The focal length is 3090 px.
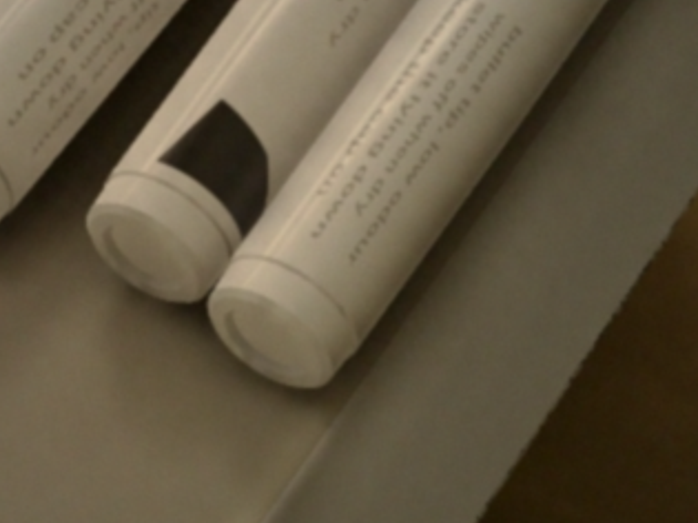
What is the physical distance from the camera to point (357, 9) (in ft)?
1.11

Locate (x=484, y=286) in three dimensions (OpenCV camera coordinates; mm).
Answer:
(15, 3, 337)

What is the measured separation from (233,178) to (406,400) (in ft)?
0.10

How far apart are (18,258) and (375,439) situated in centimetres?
4.5

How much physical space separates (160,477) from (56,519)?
0.039ft

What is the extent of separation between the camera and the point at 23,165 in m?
0.33

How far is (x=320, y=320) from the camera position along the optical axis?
317 millimetres

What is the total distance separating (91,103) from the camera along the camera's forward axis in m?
0.34

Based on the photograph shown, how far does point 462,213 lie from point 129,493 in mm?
50

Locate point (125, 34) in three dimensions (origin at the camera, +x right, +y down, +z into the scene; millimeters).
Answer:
(-25, -25, 340)

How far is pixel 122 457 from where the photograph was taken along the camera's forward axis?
1.064 ft

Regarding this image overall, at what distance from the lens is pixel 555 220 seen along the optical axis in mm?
342

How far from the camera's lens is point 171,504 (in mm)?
321

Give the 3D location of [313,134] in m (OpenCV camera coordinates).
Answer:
(-0.004, -0.014, 0.335)

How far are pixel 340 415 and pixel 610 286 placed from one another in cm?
3.4

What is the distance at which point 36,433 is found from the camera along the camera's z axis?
32.6cm

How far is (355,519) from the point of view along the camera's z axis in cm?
32.1
